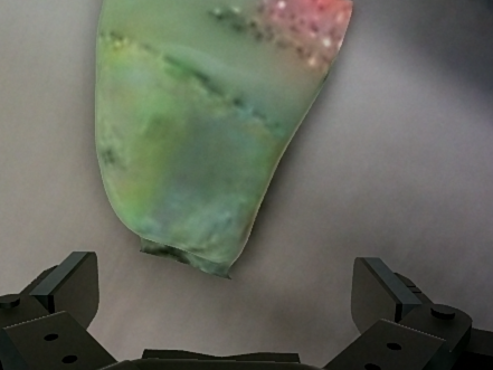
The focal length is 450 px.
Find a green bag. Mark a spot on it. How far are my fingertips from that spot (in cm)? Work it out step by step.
Where the fingertips would meet: at (224, 275), depth ≈ 15.6 cm
Green bag: at (193, 138), depth ≈ 18.5 cm
Forward = object depth − fingertip depth = 18.5 − 15.6 = 2.9 cm
Right of the fingertips ≈ -1.2 cm
Down from the fingertips ≈ -5.2 cm
Straight-line distance = √(forward² + right² + down²) = √(2.9² + (-1.2)² + (-5.2)²) = 6.1 cm
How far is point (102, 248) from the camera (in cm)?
21.8
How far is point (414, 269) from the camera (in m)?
0.217
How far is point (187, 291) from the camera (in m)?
0.222
